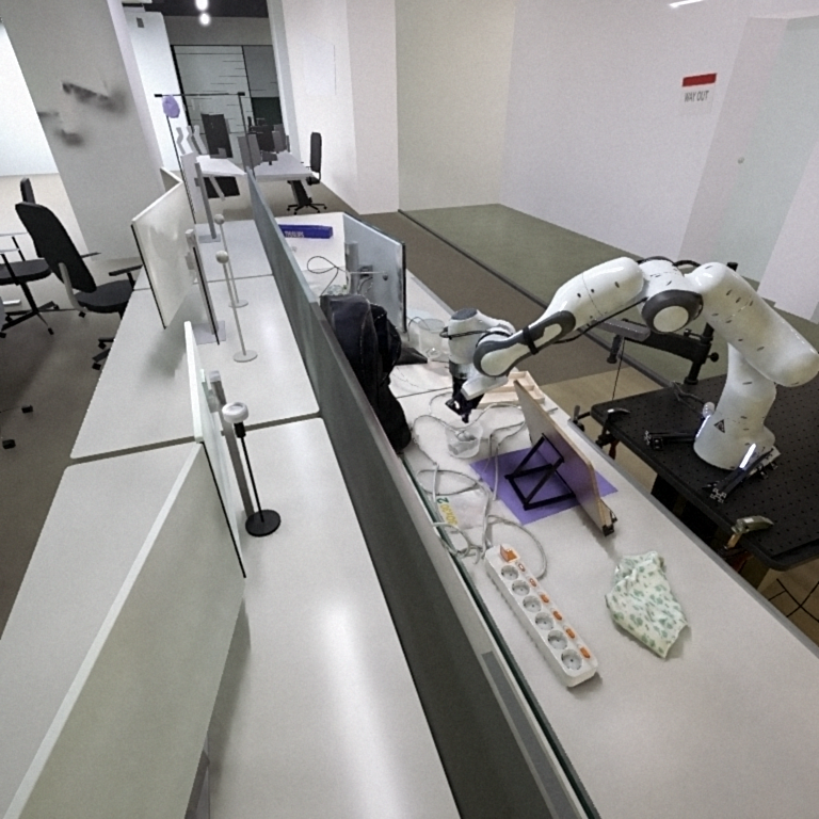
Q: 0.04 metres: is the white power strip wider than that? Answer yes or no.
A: yes
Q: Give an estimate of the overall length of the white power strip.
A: 0.31 metres
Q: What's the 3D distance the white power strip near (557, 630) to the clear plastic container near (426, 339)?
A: 1.26 metres
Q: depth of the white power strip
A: 0.96 metres
